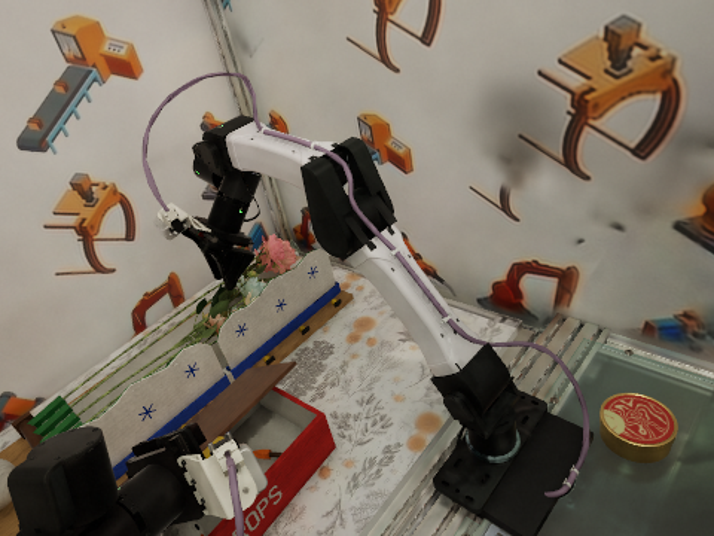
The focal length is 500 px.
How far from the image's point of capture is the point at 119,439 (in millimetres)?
766

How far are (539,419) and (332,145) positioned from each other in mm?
474

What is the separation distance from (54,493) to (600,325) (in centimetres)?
83.1

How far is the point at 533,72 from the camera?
0.722 m

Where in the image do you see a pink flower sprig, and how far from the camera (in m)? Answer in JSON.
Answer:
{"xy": [274, 249], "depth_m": 1.081}

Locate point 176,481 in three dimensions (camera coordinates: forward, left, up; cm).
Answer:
(46.4, 17.3, -20.4)

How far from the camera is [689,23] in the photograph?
0.587 m

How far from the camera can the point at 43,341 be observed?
0.967 m

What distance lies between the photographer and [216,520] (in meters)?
0.692

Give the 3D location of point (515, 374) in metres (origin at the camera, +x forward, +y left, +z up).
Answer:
(0.831, -0.254, -0.172)

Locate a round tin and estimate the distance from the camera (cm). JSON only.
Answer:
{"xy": [621, 423], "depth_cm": 68.3}

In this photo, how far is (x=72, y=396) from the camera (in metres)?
0.974

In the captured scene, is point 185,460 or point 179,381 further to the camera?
point 179,381

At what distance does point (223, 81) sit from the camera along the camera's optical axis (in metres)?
1.137

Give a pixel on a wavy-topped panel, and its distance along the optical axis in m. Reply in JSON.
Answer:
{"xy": [256, 332], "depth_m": 0.927}

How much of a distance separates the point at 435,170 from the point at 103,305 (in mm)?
748

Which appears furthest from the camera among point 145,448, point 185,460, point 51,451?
point 145,448

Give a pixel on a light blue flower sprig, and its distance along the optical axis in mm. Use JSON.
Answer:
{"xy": [259, 288], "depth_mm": 988}

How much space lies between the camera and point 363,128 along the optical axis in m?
0.985

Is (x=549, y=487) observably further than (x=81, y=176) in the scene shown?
No

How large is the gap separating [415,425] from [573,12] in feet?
1.983
